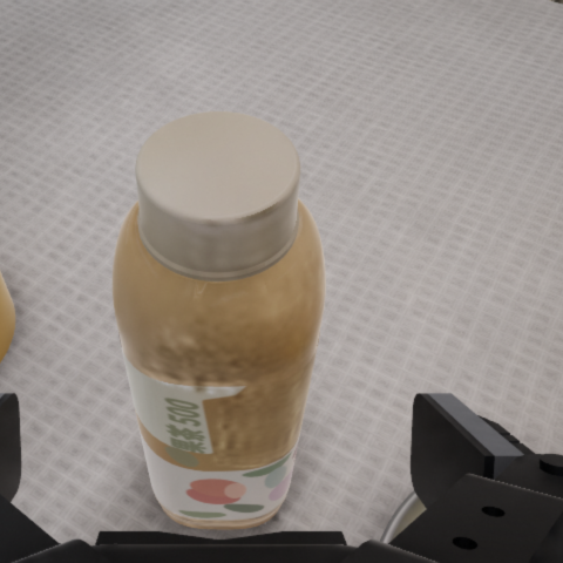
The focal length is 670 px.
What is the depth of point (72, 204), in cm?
40.7
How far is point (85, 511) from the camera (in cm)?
28.7
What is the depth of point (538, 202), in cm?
40.1
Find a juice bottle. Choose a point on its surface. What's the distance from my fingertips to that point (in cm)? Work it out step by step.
Where the fingertips would meet: pixel (215, 427), depth ~ 15.1 cm
Juice bottle: pixel (197, 367), depth ~ 17.6 cm
Forward = object depth - fingertip depth = 17.6 - 15.1 = 2.5 cm
Right of the fingertips ~ -0.4 cm
Down from the fingertips ~ -1.0 cm
Straight-line distance = sqrt(forward**2 + right**2 + down**2) = sqrt(2.5**2 + (-0.4)**2 + (-1.0)**2) = 2.7 cm
